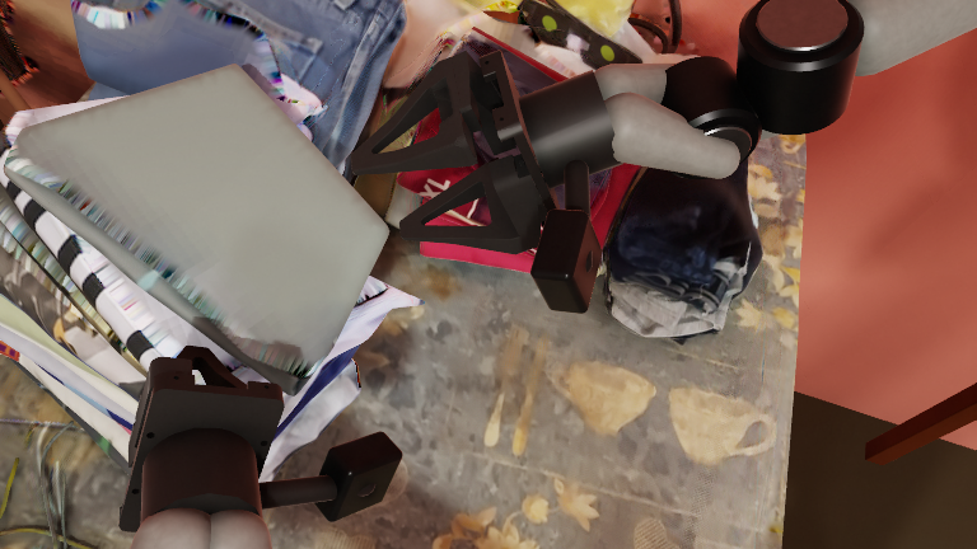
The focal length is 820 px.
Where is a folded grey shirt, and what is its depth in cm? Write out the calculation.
Position in the image: (214, 235)
Edge pixels: (101, 104), (351, 311)
Apparent span = sqrt((351 - 101)^2 + (311 - 104)^2) = 325 px
Real span: about 22.0 cm
Distance = focal length * real span / apparent span = 820 * 22.0 / 325 = 55.5 cm
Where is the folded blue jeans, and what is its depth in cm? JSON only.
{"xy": [328, 120], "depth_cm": 66.6}
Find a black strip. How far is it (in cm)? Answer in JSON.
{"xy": [593, 52], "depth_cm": 90.5}
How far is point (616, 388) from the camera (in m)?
0.797
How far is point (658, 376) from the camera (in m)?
0.810
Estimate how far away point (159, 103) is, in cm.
55.6
